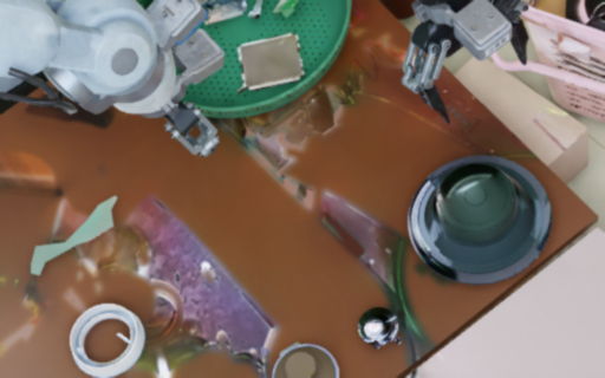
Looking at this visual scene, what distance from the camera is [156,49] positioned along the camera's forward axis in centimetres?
137.1

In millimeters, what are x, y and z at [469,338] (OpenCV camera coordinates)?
(176, 157, 1518)

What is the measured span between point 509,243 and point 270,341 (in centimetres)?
27.7

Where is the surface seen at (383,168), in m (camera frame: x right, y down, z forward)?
(0.091, -0.023, 1.631)

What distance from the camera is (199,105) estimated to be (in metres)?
1.657

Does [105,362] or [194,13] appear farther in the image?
[105,362]

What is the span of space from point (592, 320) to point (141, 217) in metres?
0.521

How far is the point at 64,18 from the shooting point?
1.296 metres

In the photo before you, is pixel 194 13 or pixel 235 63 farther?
pixel 235 63

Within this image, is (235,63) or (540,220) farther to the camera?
(235,63)

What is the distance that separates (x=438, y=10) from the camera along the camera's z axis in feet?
4.492

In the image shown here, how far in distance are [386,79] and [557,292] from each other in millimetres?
333

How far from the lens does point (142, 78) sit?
1.367 metres

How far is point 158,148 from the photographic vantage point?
169.9cm

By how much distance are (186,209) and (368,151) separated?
218mm

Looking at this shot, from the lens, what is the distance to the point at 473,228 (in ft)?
4.961

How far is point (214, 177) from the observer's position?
1666mm
